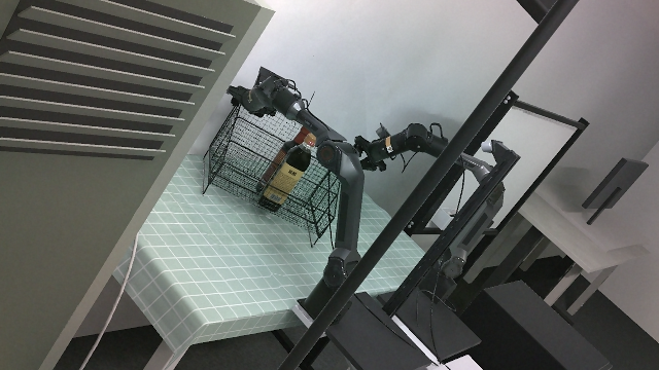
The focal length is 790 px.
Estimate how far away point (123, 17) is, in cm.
118.4
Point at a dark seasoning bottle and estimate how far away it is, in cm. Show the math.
Location: (295, 172)
Edge pixels: (285, 155), (306, 169)
Span in the image = √((306 - 285)² + (169 - 155)²) = 25 px
Actual span ≈ 6.7 cm
Distance from the camera = focal length · actual span / span in the image = 790 · 6.7 / 25 = 211.7 cm
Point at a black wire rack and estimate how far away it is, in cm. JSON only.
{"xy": [216, 137], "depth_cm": 226.7}
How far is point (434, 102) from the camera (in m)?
3.122
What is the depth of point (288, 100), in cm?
191.7
